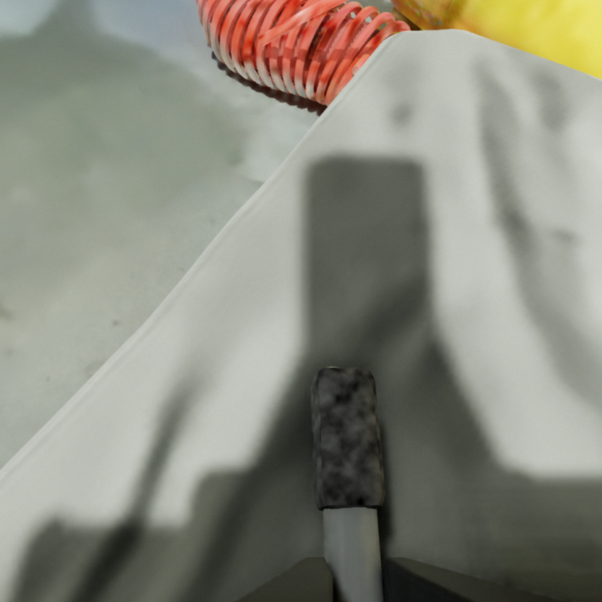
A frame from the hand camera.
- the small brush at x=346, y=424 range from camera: 71 mm.
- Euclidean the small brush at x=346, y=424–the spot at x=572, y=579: 42 mm.
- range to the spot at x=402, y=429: 87 mm.
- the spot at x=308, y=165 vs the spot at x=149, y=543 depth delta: 40 mm.
